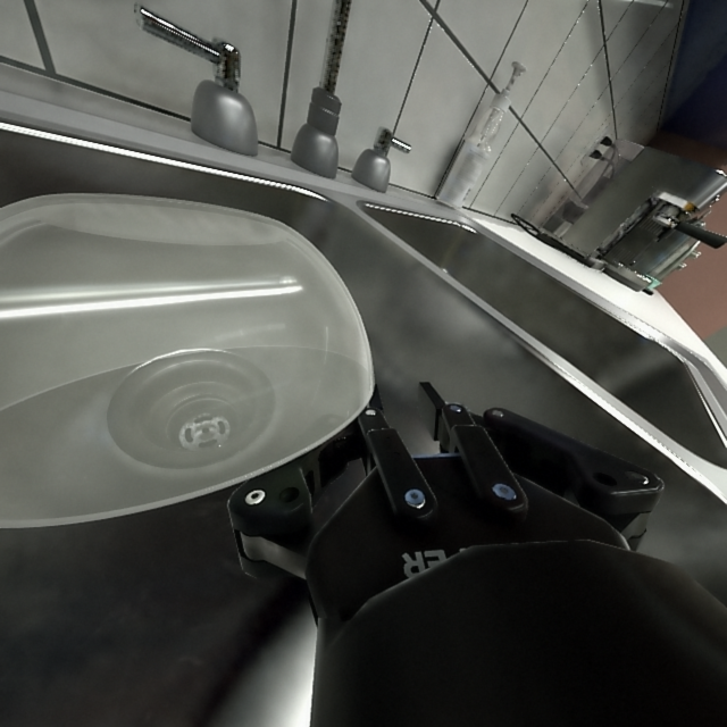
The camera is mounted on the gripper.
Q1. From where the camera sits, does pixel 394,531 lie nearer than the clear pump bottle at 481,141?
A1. Yes

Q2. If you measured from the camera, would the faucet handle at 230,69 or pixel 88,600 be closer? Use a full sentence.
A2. Weighing the faucet handle at 230,69 against pixel 88,600 for camera distance, the nearer is pixel 88,600.

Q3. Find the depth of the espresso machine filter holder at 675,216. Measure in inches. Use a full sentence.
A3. From where the picture was taken, the espresso machine filter holder at 675,216 is about 28.3 in away.

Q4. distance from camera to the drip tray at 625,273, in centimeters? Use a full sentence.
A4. The drip tray at 625,273 appears at a camera distance of 88.5 cm.

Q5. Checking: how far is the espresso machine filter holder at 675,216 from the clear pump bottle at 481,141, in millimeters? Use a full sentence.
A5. The clear pump bottle at 481,141 lies at a distance from the espresso machine filter holder at 675,216 of about 685 mm.

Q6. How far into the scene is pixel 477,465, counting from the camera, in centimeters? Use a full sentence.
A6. In this image, the depth of pixel 477,465 is roughly 8.1 cm.

